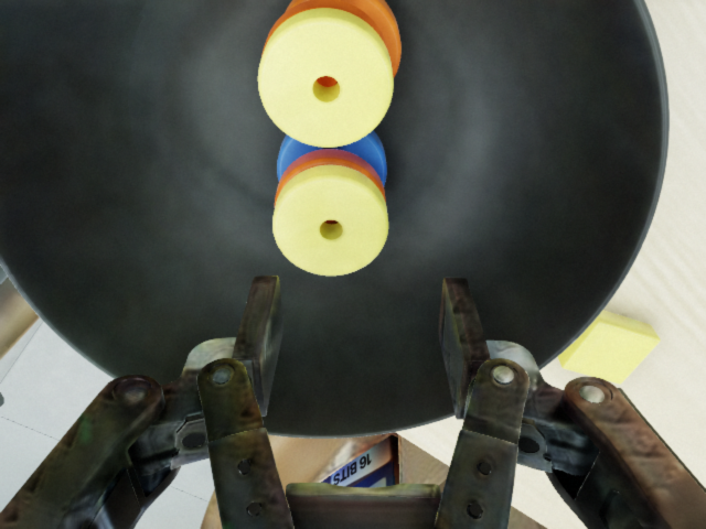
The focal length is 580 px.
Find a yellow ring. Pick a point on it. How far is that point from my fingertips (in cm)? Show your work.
Where the fingertips would meet: pixel (360, 294), depth ≈ 17.8 cm
Yellow ring: pixel (312, 58), depth ≈ 15.0 cm
Forward = object depth − fingertip depth = 15.0 − 17.8 = -2.8 cm
Right of the fingertips ≈ -1.3 cm
Down from the fingertips ≈ -6.3 cm
Straight-line distance = √(forward² + right² + down²) = √((-2.8)² + (-1.3)² + (-6.3)²) = 7.0 cm
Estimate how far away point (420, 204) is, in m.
0.21
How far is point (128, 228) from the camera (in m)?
0.19
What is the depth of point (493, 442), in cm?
11.1
